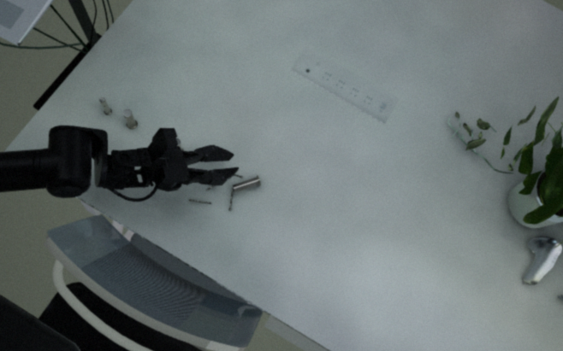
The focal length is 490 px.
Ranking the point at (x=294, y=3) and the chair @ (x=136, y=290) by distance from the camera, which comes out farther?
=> Looks like the point at (x=294, y=3).
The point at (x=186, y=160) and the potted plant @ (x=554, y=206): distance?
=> They're about 0.813 m apart.
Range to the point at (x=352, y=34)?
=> 1.353 m, roughly.
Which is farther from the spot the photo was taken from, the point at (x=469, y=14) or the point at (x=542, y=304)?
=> The point at (x=469, y=14) is the farther one.
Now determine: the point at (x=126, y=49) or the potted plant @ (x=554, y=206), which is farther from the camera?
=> The point at (x=126, y=49) is deeper.
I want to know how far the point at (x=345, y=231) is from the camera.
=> About 1.177 m from the camera.
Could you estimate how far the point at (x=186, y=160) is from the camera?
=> Somewhere near 1.046 m.
